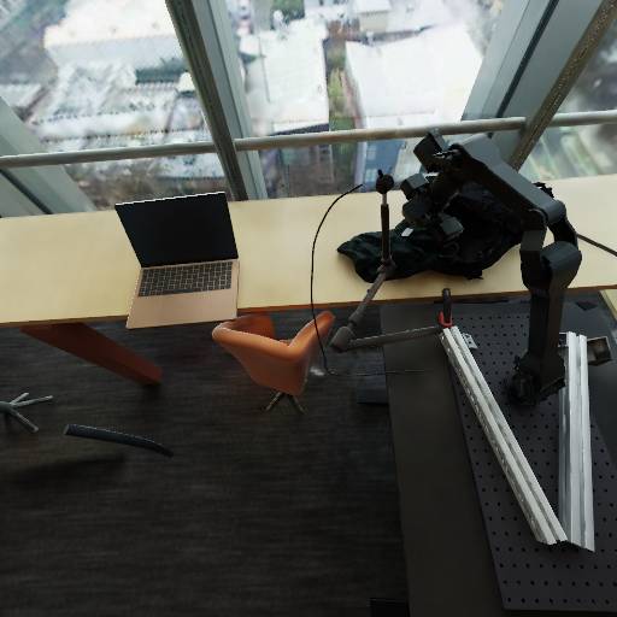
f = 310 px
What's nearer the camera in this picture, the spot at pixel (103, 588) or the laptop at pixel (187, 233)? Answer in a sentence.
Comparing the spot at pixel (103, 588) with the laptop at pixel (187, 233), the nearer to the camera is the laptop at pixel (187, 233).
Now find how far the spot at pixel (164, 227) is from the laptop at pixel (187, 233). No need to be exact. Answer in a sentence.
As the crow flies, the laptop at pixel (187, 233) to the spot at pixel (164, 227) is 7 cm.
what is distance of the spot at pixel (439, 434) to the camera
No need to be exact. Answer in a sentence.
Seen from the camera, the spot at pixel (439, 434) lies at a depth of 72 cm.
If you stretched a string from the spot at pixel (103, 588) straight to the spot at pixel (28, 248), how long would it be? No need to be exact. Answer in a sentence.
The vector from the spot at pixel (103, 588) to the spot at pixel (28, 248) has a length of 135 cm.
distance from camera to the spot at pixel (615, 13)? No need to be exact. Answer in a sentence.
The estimated depth of the spot at pixel (615, 13) from the camera is 74 cm.
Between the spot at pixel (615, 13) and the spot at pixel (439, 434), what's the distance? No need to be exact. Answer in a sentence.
The real-world distance between the spot at pixel (615, 13) and the spot at pixel (439, 434) is approximately 110 cm.
